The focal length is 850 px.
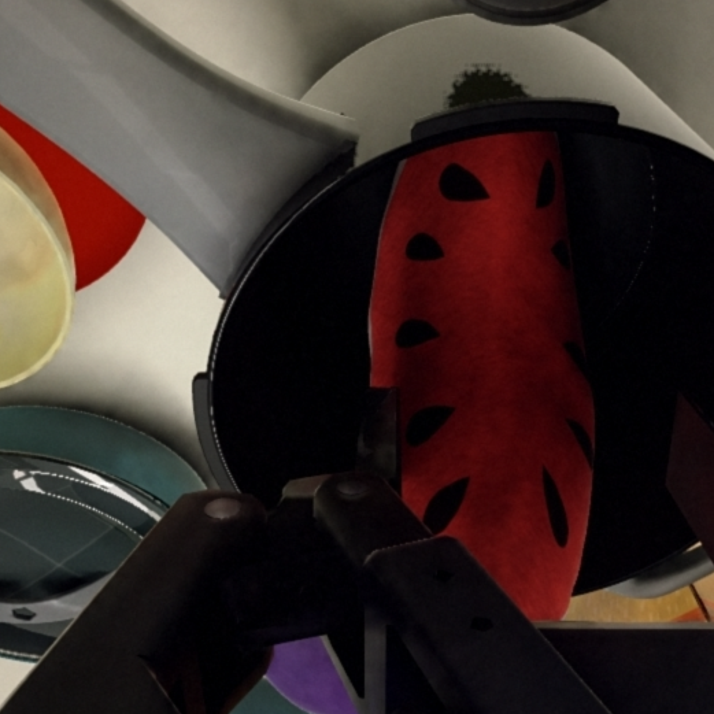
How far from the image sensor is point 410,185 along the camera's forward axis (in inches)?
7.67

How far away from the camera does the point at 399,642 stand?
3.89 inches

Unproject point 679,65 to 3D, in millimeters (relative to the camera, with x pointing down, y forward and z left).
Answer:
(-71, 207, -78)

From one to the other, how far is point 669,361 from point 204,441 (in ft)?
0.381

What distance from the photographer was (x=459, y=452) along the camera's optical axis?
165 millimetres

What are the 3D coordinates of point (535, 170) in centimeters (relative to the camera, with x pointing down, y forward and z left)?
(-4.0, 18.2, -3.8)

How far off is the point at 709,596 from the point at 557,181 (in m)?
0.152

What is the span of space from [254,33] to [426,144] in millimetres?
89

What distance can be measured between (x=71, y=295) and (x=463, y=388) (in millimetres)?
90

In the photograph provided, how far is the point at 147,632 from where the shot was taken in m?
0.093

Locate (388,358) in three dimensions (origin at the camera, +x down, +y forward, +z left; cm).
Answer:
(0.0, 18.9, -0.7)

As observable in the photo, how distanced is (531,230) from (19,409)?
16.7 cm

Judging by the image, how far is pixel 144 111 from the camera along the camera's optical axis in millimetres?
132

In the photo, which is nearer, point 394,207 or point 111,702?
point 111,702

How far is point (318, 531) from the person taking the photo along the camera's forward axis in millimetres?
122

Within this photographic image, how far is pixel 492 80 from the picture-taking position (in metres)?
0.142

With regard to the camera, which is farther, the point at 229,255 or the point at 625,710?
the point at 229,255

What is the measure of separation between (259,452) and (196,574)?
0.080m

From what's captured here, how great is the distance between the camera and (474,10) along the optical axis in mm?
135

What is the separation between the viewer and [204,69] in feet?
0.430

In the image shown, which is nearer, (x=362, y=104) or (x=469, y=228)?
(x=362, y=104)

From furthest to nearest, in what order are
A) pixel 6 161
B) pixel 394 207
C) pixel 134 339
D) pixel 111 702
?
pixel 134 339 → pixel 394 207 → pixel 6 161 → pixel 111 702

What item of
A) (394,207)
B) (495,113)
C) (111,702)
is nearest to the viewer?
(111,702)
